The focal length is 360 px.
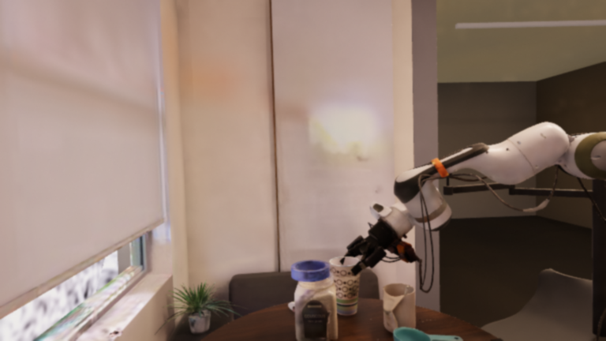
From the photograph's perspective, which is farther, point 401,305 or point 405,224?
point 405,224

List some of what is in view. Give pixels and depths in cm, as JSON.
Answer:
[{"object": "patterned cup", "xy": [340, 269], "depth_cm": 100.2}, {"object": "blue ring", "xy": [319, 272], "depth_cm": 87.0}]

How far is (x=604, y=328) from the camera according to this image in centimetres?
132.2

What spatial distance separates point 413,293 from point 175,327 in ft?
5.263

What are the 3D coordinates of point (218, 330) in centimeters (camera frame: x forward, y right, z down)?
(95.9, -22.4, 42.1)

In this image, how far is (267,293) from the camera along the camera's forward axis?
7.529ft

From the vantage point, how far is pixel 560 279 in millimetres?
2069

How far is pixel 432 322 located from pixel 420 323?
0.030m

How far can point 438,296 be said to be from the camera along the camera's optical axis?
2526mm

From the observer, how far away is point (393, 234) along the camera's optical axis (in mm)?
1033

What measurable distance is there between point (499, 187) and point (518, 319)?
1.209 meters

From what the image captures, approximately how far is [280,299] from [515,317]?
56.75 inches

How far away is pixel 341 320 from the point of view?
39.03 inches

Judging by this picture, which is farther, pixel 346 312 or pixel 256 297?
pixel 256 297

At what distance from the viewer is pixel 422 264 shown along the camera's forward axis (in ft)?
8.227

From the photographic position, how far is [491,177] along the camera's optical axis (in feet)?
3.018

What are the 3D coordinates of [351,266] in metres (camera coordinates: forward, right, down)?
(0.999, 0.133, 0.263)

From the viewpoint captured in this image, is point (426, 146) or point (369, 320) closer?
point (369, 320)
